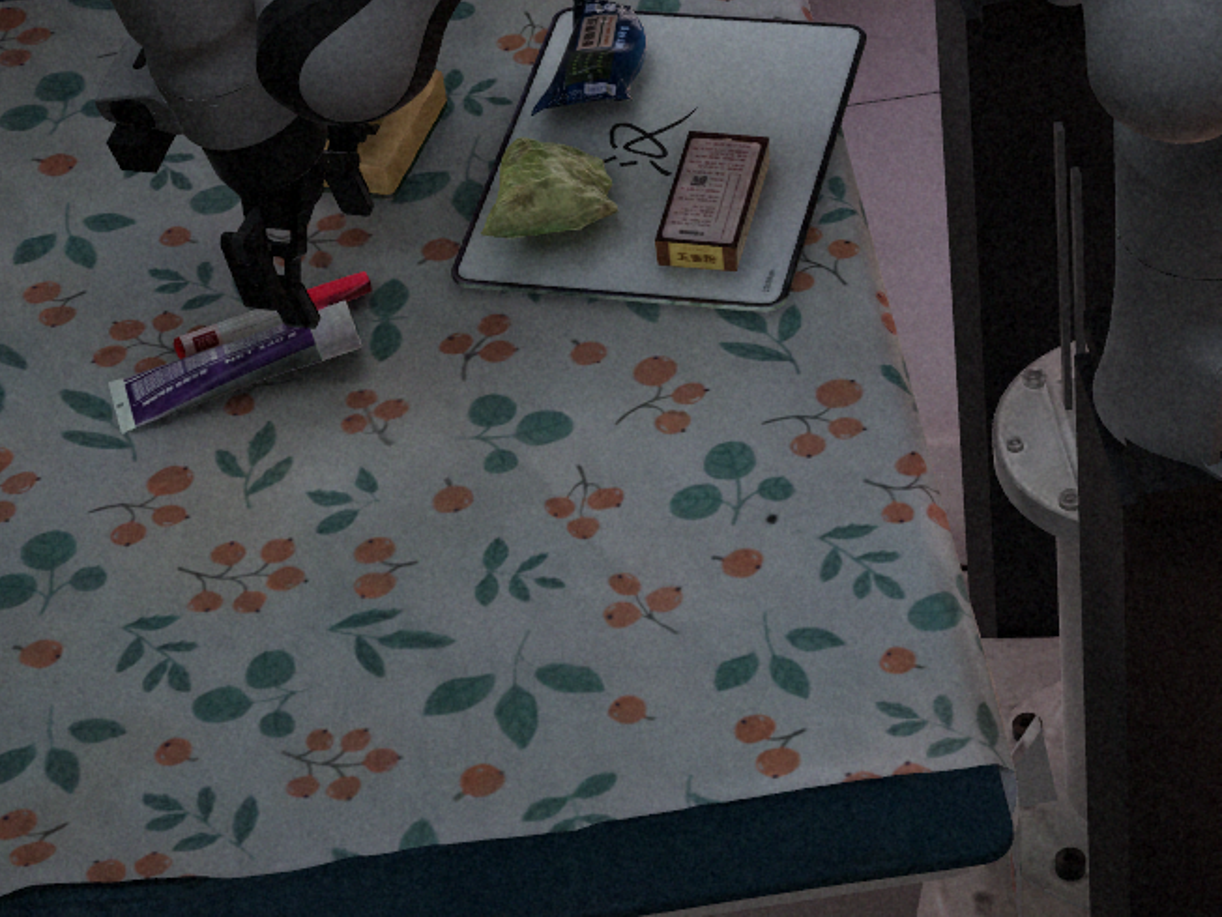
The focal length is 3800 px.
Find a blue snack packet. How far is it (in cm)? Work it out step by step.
Location: (607, 27)
Edges: (563, 54), (634, 80)
Apparent size = sqrt((634 - 563)^2 + (80 - 54)^2) = 76 px
True size: about 5.6 cm
Depth = focal length * true size / apparent size = 3800 * 5.6 / 76 = 280.0 cm
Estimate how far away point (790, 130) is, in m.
2.616
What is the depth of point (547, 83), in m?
2.687
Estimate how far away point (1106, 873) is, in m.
2.672
